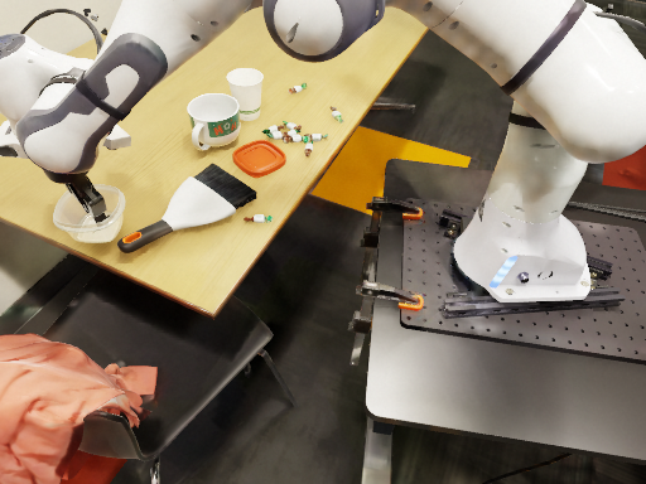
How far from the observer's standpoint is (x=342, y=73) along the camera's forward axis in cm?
139.1

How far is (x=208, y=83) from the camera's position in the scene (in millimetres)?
1316

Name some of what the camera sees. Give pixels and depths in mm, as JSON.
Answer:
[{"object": "red lid", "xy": [268, 156], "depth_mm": 1102}, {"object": "white paper cup", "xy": [246, 95], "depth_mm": 1140}, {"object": "white mug", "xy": [206, 115], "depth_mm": 1153}]

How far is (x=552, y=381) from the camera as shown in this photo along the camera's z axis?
695mm

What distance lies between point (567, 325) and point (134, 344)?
0.899 m

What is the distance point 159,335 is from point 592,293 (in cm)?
90.0

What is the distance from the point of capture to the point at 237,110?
1.081 metres

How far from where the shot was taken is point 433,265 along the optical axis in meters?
0.822

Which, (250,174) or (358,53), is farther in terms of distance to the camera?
(358,53)

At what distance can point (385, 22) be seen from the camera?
64.84 inches

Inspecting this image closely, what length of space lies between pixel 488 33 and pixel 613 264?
0.578 m

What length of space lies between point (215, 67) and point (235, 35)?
0.213m

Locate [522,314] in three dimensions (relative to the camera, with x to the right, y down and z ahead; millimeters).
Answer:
(329, 119, 760)

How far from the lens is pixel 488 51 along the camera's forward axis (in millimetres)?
492

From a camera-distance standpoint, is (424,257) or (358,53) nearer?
(424,257)

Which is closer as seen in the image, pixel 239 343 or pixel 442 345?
pixel 442 345

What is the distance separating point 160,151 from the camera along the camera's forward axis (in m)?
1.104

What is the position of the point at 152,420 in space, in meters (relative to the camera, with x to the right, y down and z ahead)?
(-0.352, 0.367, 0.950)
